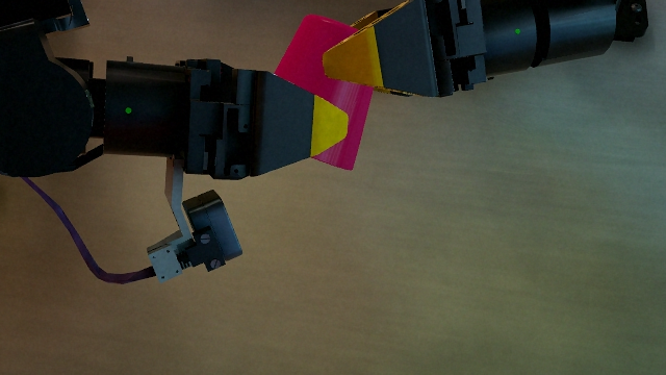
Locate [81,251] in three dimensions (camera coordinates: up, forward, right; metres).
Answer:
(-0.042, 0.483, -0.164)

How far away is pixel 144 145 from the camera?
1.443 feet

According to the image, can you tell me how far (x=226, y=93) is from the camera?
19.94 inches

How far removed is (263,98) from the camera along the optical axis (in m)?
0.414

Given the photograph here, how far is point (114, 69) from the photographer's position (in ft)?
1.419

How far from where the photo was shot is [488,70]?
0.488m

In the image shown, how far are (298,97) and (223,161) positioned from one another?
0.184 ft

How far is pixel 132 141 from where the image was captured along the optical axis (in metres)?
0.436

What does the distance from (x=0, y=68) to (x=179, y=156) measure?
12.5 centimetres

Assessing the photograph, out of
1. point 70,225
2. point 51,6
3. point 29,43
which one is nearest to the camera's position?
point 29,43

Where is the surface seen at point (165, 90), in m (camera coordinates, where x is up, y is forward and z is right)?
(0.057, 0.434, -0.098)

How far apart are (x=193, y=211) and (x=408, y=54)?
0.165m

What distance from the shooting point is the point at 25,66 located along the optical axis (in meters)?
0.342

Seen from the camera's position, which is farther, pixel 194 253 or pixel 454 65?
pixel 454 65

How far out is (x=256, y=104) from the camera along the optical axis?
0.416 metres

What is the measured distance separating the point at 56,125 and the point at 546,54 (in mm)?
313

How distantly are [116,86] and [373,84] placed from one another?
0.149 meters

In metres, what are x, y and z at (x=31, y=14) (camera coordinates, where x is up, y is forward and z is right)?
(0.097, 0.415, -0.169)

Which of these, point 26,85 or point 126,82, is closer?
point 26,85

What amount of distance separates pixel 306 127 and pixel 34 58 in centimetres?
15.0

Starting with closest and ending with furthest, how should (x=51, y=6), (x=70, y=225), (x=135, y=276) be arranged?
1. (x=51, y=6)
2. (x=135, y=276)
3. (x=70, y=225)

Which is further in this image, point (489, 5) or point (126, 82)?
point (489, 5)

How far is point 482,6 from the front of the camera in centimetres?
47.6
